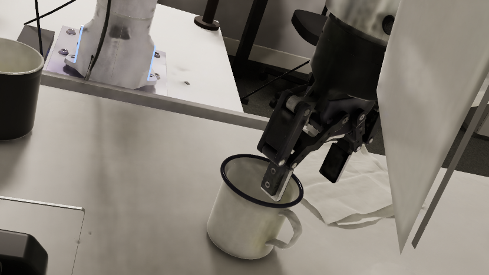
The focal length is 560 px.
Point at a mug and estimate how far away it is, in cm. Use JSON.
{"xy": [5, 102], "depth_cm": 61.0}
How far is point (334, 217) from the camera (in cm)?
72.5
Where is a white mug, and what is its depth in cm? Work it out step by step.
Position in the image: (252, 229)
Edges: (216, 199), (298, 218)
Size in the image = √((298 − 216)² + (218 − 199)²) = 84 px
Actual size ≈ 9.0 cm
Distance from the camera = focal length × actual size ÷ size in the image = 560 × 9.0 ÷ 84 = 60.0 cm
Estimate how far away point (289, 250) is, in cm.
64.4
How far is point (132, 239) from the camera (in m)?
0.575
